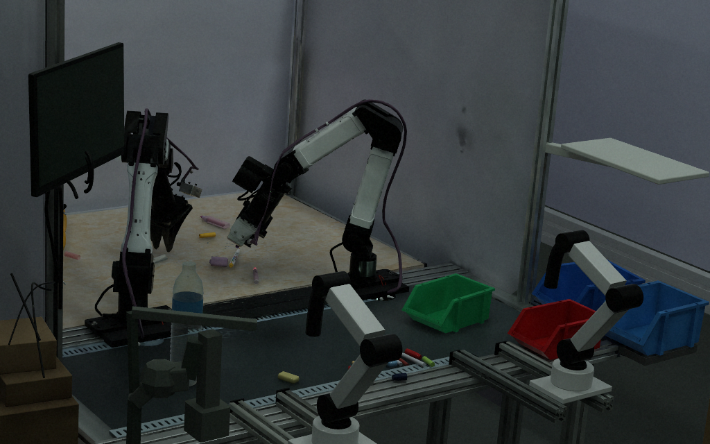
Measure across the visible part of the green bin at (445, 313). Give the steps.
Physical size ≈ 19.4 cm
Edges: (413, 288), (488, 317)
Size in the image = √((488 − 413)² + (317 − 288)²) = 80 px
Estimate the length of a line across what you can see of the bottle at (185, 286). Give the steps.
Physical size ≈ 5.8 cm
Edges: (173, 286), (203, 287)
Size in the image = √((203 − 173)² + (287 − 286)²) = 30 px
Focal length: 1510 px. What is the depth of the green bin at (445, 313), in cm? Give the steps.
Depth = focal length × physical size / size in the image = 1510 × 19.4 / 80 = 366.2 cm
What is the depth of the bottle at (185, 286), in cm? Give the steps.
Depth = focal length × physical size / size in the image = 1510 × 5.8 / 30 = 291.9 cm
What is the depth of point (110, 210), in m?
4.013
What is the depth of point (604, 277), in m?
2.892
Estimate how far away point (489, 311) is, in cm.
346.3
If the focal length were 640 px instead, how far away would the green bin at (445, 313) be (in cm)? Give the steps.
Depth = focal length × physical size / size in the image = 640 × 19.4 / 80 = 155.2 cm
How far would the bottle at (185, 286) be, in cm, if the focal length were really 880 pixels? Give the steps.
Depth = focal length × physical size / size in the image = 880 × 5.8 / 30 = 170.1 cm
